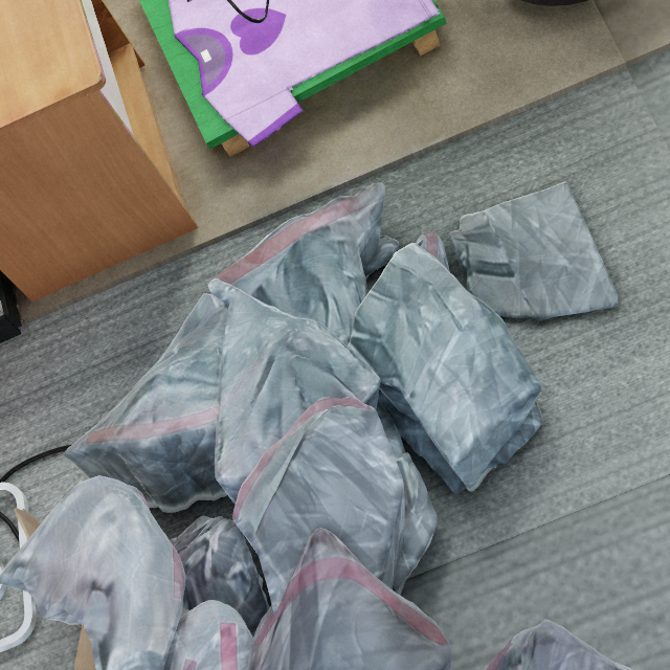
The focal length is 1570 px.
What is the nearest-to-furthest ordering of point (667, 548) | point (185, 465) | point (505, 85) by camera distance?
point (667, 548)
point (185, 465)
point (505, 85)

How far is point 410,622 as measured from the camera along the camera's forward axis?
6.876 feet

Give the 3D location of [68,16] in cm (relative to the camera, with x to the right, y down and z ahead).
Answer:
(-40.9, -48.9, 241.0)

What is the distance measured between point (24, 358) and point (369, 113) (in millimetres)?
733

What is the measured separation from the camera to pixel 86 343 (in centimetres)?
269.8

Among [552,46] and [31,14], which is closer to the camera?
[31,14]

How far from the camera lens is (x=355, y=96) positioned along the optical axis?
108.23 inches

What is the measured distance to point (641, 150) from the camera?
2560 millimetres

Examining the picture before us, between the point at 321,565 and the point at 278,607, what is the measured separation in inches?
3.43

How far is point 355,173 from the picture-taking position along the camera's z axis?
267.9 cm

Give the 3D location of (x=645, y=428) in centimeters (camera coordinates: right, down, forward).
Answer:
(46.5, 14.0, 235.0)

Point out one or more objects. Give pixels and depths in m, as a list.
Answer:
- grey plastic bag (98,539): 2.140 m
- board (214,120): 2.697 m

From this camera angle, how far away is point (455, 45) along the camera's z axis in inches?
107.75

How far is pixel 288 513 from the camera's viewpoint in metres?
2.162

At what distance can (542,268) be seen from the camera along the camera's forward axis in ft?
8.178

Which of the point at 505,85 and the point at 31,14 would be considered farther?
the point at 505,85

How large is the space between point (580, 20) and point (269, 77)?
541 millimetres

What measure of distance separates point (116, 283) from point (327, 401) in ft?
2.084
